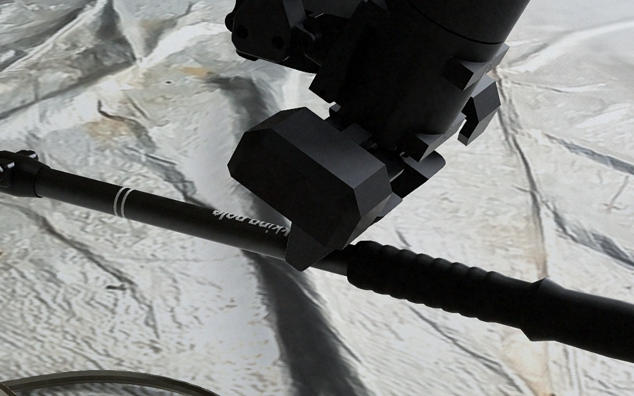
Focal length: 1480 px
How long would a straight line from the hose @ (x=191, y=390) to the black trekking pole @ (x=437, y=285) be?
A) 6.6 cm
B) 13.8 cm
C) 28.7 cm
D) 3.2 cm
B
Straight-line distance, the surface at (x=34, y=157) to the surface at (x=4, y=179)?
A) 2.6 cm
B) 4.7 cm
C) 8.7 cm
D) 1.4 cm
A
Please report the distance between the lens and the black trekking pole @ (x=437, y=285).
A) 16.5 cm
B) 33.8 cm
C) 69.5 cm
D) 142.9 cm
C
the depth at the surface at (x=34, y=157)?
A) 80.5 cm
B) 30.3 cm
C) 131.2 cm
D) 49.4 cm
A
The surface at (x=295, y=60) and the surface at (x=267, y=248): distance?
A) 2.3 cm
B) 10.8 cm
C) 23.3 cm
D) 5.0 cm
B
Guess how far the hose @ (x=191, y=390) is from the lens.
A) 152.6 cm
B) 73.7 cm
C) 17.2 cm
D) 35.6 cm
B
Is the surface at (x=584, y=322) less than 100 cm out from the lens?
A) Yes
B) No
A
